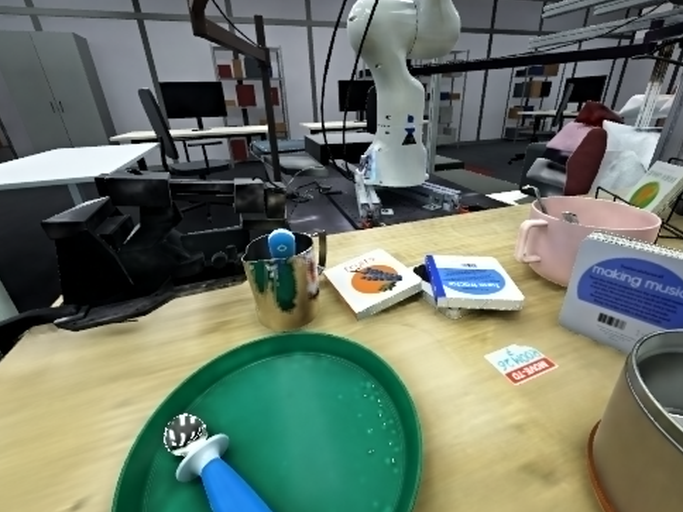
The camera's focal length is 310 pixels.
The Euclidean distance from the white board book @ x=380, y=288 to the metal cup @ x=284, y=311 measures 112mm.
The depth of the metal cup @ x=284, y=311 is 318mm.
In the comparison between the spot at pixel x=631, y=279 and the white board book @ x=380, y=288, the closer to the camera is the spot at pixel x=631, y=279.
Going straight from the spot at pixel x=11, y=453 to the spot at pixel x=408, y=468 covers 273mm.
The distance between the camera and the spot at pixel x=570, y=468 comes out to 201mm.
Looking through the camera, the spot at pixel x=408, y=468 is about 199mm away.
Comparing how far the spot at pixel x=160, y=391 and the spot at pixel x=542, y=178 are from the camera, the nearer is the spot at pixel x=160, y=391.
